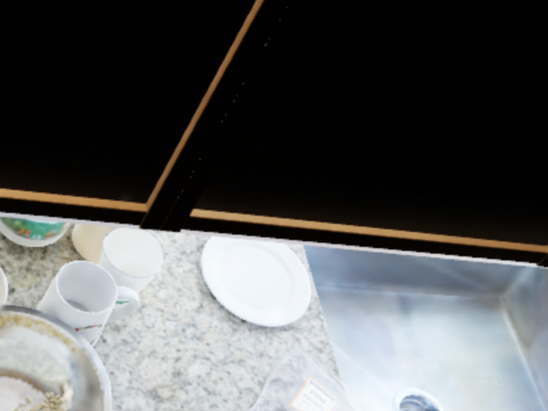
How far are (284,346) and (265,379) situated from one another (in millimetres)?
75

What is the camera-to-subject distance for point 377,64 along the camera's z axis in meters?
0.76

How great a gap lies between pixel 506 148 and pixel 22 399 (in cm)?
76.8

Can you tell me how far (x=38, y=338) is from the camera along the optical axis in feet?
4.49

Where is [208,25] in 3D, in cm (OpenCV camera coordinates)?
(-4.4, -11.9, 68.8)

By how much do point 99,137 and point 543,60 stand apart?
1.104 ft

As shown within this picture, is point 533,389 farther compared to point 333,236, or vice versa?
point 533,389

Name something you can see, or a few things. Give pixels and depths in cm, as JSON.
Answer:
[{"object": "steel bowl", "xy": [6, 356], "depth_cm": 136.4}, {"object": "white mug", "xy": [77, 292], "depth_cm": 145.8}, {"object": "white plate", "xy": [285, 285], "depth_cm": 168.1}]

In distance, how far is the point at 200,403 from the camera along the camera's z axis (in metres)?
1.47

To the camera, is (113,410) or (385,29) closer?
(385,29)

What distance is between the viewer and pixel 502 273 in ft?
6.84

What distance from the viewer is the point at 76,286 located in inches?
56.99

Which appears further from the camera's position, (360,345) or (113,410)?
(360,345)

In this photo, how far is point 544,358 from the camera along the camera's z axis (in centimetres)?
203.9

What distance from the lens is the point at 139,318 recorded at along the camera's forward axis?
1.52 meters

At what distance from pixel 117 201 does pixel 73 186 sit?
0.04m

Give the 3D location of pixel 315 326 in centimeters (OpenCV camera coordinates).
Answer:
(6.5, 19.1, 165.8)

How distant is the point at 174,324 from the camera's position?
153.8cm
